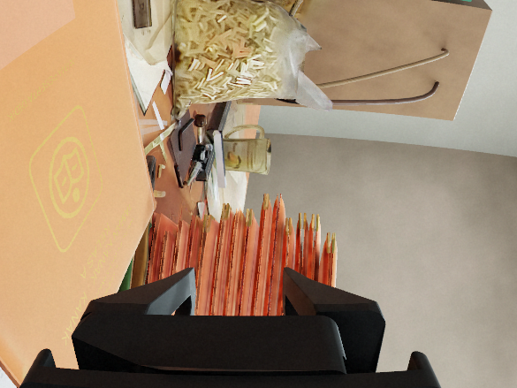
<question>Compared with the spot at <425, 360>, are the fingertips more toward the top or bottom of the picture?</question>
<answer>top</answer>
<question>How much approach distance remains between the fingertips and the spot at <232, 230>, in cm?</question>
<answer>32.9 cm</answer>
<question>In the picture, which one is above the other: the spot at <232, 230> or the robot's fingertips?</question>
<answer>the spot at <232, 230></answer>
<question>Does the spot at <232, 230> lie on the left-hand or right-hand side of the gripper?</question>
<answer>left</answer>
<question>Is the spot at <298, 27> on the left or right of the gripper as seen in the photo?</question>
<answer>right</answer>
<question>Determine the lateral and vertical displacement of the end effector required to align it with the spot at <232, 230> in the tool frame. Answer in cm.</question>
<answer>left 1.7 cm; down 12.7 cm</answer>
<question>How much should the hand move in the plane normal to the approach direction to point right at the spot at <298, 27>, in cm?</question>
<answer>right 6.6 cm; up 11.5 cm</answer>
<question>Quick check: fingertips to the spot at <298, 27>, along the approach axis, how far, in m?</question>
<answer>0.425 m</answer>
